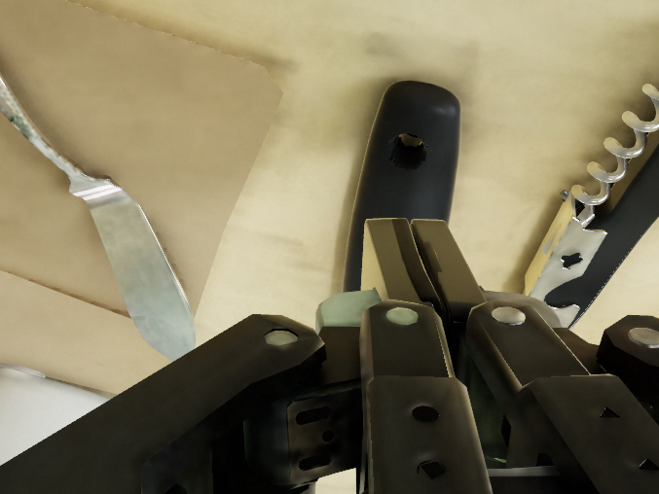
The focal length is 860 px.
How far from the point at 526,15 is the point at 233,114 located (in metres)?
0.078

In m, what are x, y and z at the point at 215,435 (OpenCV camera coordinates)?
(-0.014, 0.023, 0.106)

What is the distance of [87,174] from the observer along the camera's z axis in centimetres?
24.9

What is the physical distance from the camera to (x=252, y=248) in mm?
279

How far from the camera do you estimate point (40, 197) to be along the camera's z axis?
0.265 m

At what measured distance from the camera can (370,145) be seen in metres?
0.224

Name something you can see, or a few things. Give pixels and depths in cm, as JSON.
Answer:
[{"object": "black corkscrew", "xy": [562, 257], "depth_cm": 25.0}, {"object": "silver butter knife", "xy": [163, 292], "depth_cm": 27.8}]

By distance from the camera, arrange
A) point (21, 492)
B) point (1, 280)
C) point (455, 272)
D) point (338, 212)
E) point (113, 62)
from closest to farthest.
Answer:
point (21, 492)
point (455, 272)
point (113, 62)
point (338, 212)
point (1, 280)

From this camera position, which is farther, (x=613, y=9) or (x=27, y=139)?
(x=27, y=139)

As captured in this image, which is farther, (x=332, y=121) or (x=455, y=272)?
(x=332, y=121)

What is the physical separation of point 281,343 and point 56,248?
0.189 meters

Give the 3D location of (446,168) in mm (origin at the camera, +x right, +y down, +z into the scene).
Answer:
(30, -20, 221)

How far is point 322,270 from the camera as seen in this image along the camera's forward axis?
285 mm

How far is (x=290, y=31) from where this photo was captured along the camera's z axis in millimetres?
207

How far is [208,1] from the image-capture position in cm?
20.2

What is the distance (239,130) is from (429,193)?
0.053m

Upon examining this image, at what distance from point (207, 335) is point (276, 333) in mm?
211

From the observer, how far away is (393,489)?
8.6 centimetres
